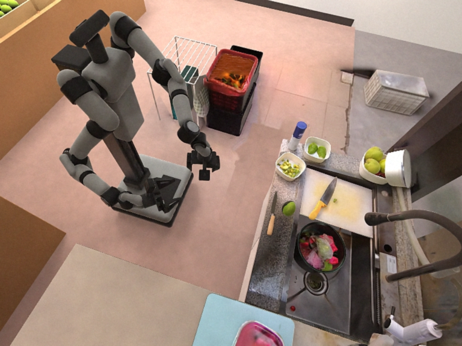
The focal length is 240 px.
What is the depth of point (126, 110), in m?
1.114
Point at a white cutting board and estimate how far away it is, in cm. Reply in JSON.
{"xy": [348, 205], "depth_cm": 119.1}
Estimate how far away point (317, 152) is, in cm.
128.9
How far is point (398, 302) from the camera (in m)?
0.947
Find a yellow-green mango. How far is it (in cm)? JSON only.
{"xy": [376, 152], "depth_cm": 119.4}
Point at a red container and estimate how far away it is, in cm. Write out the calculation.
Position in the image: (221, 75)
Endpoints: (210, 66), (251, 78)
Size in the image = √((251 - 210)² + (78 - 66)²) = 43 px
True size ≈ 36.7 cm
Depth = focal length × true size / size in the image = 240 × 36.7 / 43 = 204.8 cm
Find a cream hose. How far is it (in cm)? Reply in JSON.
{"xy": [417, 247], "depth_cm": 94.4}
